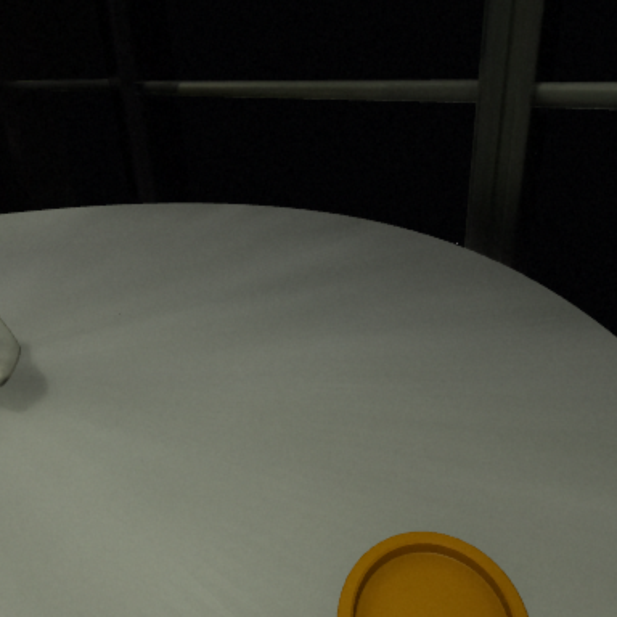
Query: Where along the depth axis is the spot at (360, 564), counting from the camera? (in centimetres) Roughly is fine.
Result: About 14 centimetres
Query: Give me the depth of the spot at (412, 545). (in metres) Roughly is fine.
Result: About 0.15 metres
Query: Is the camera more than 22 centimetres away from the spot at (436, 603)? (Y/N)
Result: N
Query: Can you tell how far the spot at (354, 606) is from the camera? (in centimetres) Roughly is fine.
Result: About 13 centimetres
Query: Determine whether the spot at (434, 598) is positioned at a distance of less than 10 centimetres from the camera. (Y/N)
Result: N
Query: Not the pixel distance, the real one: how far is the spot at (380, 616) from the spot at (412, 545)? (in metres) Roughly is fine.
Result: About 0.02 metres
